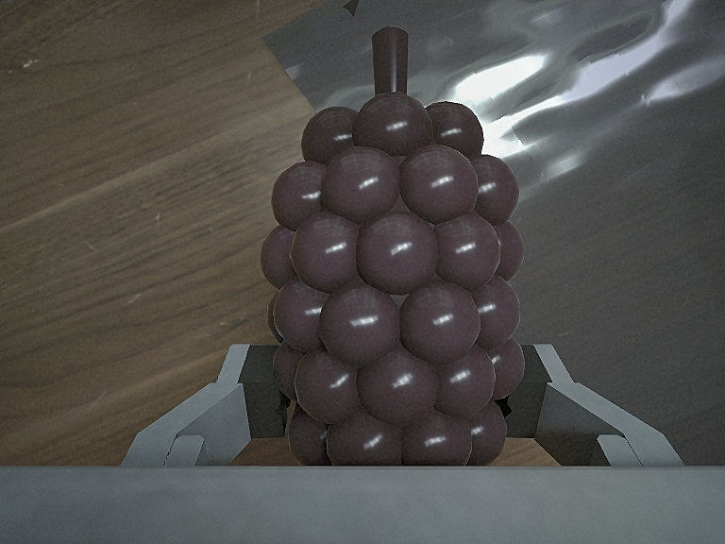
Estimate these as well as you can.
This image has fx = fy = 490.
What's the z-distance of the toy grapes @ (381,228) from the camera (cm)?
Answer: 9.3 centimetres
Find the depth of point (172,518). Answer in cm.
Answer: 7.2 centimetres
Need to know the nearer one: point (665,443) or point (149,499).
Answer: Point (149,499)
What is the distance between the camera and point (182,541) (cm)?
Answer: 6.9 centimetres
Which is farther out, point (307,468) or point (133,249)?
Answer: Point (133,249)
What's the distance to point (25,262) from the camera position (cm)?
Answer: 26.9 centimetres
